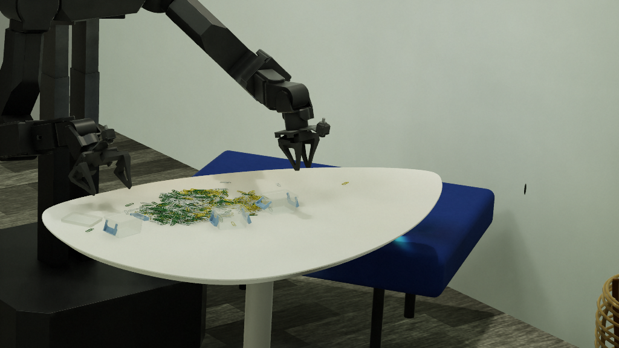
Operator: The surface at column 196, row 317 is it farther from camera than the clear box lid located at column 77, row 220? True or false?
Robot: True.
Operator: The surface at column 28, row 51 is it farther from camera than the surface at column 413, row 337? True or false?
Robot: False.
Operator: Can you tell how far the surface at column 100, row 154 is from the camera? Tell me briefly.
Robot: It's 446 cm away.
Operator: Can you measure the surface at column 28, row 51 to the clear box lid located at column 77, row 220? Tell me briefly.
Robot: It comes to 52 cm.
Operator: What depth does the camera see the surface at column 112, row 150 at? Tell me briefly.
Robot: The depth is 447 cm.
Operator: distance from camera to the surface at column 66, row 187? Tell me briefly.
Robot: About 501 cm from the camera.
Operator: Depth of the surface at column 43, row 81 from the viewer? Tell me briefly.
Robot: Close to 494 cm.
